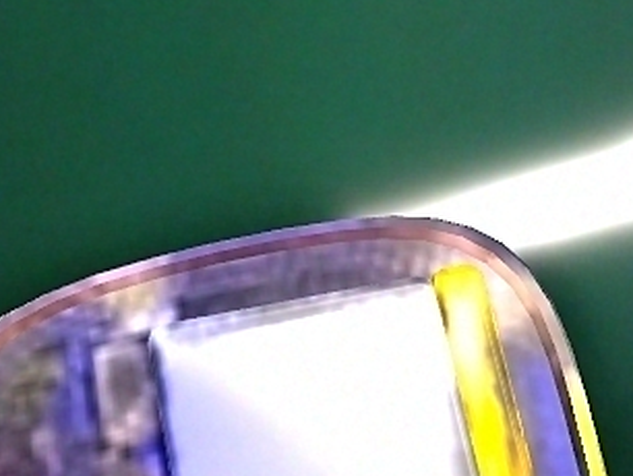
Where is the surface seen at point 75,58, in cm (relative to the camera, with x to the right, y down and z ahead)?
(-1.7, -1.3, 11.2)

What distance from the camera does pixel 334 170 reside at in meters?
0.110

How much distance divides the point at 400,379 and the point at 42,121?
0.111 ft

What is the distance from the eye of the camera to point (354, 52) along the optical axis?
0.113 m

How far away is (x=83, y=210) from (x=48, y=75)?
0.035 ft

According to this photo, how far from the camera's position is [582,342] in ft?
0.349

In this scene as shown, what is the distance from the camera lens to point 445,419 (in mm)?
94

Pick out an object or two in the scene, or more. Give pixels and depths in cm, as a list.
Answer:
- electronic module (247,433): 9.3 cm

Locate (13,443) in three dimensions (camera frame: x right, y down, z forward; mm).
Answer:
(-19, 13, 95)

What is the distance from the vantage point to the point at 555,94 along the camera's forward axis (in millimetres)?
112

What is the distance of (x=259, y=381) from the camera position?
0.095 meters

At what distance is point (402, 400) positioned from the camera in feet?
0.309

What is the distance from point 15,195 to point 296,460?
0.030 meters

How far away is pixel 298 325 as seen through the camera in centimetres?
9.6

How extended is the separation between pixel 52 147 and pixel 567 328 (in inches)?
1.51
